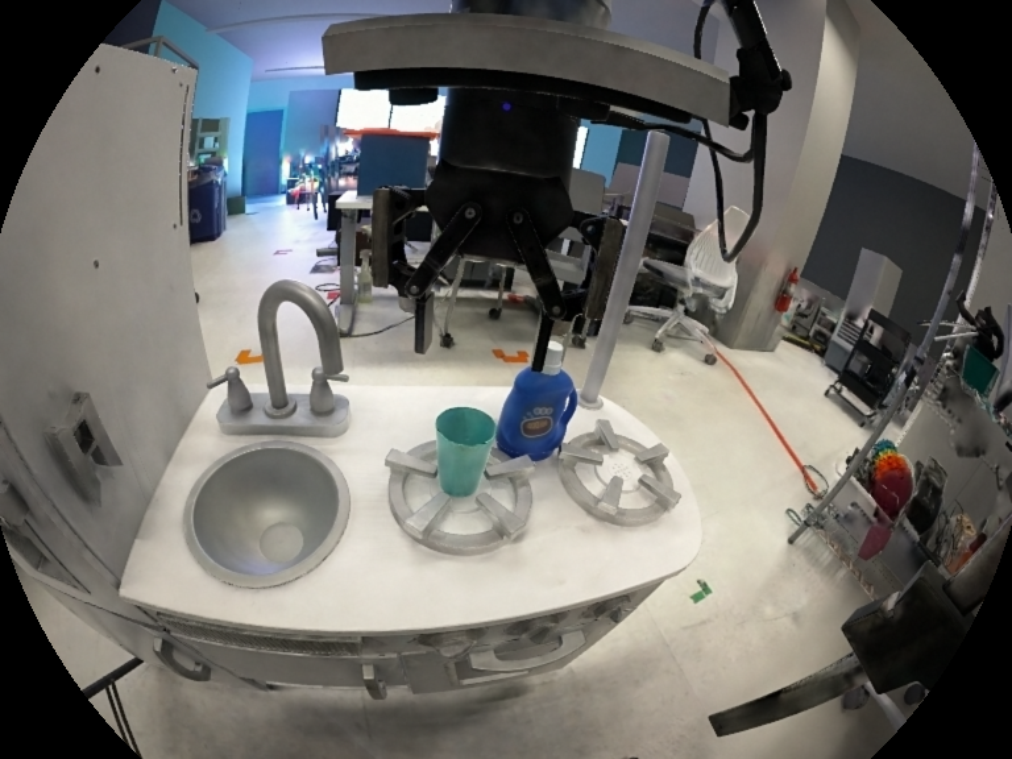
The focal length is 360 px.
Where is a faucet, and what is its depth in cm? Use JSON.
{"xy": [274, 373], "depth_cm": 31.0}
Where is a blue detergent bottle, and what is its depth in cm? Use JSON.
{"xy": [531, 409], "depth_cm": 33.3}
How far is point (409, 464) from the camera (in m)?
0.306
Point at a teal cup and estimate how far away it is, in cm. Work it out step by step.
Position in the image: (460, 430)
Edge pixels: (465, 407), (465, 496)
Size in the image = 496 - 407 = 89 px
True size ≈ 7.7 cm
Distance from the camera = focal length × true size / size in the image = 360 × 7.7 / 89 = 31.1 cm
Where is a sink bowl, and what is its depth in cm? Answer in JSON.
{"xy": [261, 486], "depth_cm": 30.8}
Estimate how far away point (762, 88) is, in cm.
7.1
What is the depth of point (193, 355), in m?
0.311
